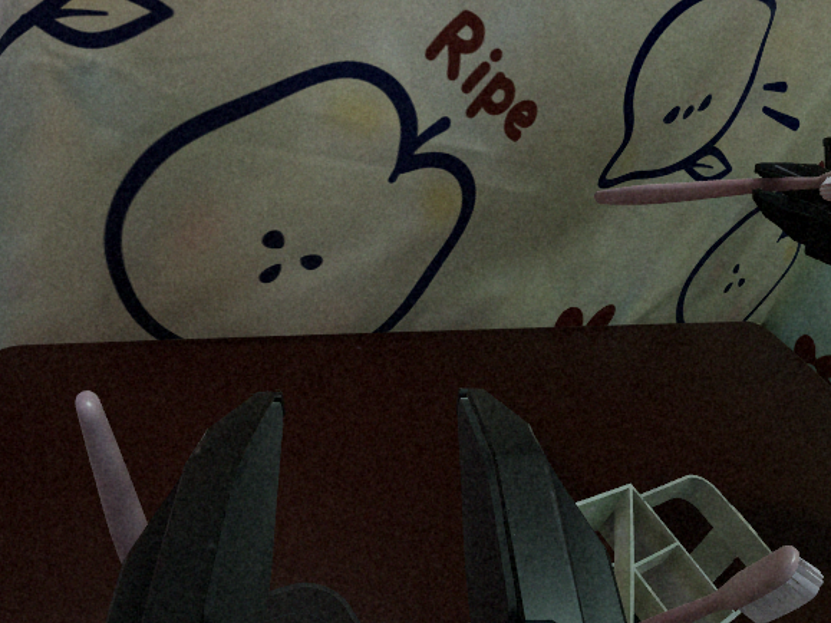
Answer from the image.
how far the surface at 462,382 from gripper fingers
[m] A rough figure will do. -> ~0.37 m
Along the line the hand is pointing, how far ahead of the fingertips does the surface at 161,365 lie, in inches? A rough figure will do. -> ~9 in
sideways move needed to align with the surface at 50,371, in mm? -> 234 mm to the left
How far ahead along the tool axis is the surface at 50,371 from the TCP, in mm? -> ~188 mm
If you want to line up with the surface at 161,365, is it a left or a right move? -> Left
